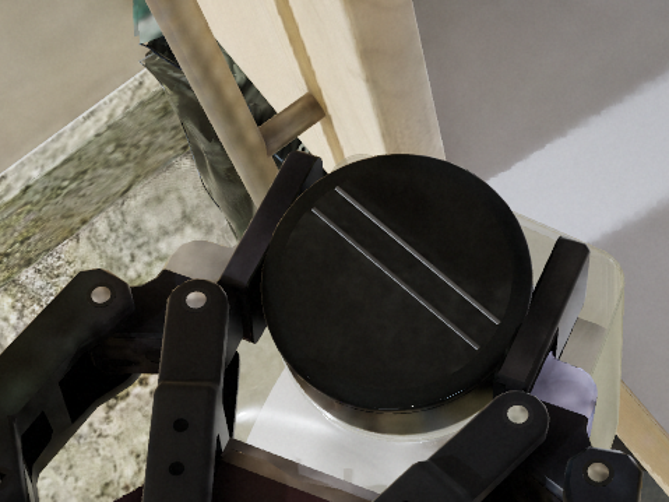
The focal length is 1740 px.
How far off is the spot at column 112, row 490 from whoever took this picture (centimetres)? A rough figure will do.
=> Depth: 121 cm.
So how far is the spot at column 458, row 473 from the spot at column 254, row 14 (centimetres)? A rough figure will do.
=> The distance is about 25 cm.
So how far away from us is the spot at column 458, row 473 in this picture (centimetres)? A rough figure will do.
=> Approximately 32 cm.
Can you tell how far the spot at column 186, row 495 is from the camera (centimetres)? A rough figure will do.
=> I'd estimate 31 cm.
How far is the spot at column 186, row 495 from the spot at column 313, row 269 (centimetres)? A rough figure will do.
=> Roughly 6 cm.
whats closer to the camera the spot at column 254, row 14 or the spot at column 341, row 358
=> The closer one is the spot at column 341, row 358.
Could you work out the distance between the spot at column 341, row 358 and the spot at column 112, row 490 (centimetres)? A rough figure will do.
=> Straight line: 90 cm.
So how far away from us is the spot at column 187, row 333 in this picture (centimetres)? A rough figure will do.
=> The depth is 34 cm.
